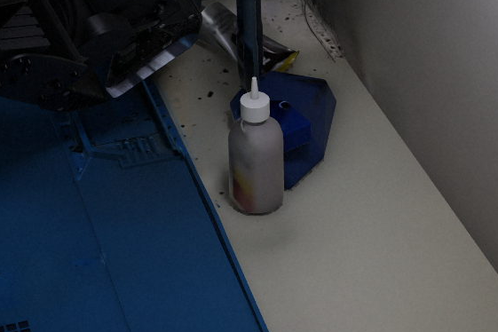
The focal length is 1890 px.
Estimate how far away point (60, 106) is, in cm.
130.2
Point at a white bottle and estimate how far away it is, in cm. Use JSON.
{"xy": [256, 157], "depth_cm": 128.8}
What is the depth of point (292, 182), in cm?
133.8
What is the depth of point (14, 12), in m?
1.046
